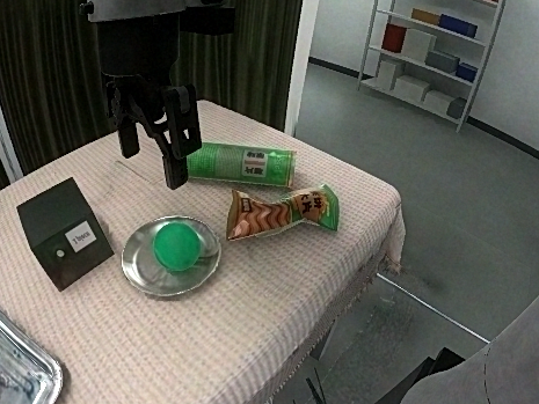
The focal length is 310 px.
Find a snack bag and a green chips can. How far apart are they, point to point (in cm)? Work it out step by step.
Snack bag: pixel (315, 211), depth ≈ 46.5 cm
Green chips can: pixel (276, 162), depth ≈ 50.3 cm
Gap across the image ≈ 10.1 cm
Depth gap = 50.3 − 46.5 = 3.8 cm
Distance = √(gap across the image² + depth gap²) = √(10.1² + 3.8²) = 10.8 cm
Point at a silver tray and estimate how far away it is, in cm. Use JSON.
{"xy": [12, 372], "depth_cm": 19.8}
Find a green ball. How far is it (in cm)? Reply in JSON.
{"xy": [167, 244], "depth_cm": 33.5}
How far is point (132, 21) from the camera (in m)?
0.18
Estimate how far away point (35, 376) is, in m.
0.21
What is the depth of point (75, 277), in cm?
32.1
